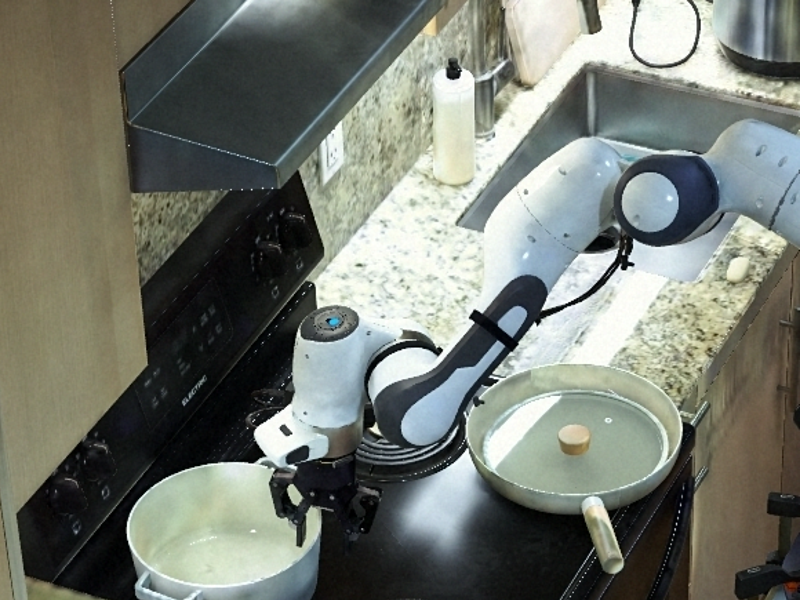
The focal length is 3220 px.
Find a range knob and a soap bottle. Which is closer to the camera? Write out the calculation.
Range knob: at (100, 460), depth ≈ 398.8 cm
Soap bottle: at (462, 163), depth ≈ 493.7 cm
Compare the depths: 398.8 < 493.7
Closer to the camera: range knob
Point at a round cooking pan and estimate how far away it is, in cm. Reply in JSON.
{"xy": [484, 417], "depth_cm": 434.4}
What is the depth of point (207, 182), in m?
3.501
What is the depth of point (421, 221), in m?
4.890
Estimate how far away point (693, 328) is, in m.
4.645
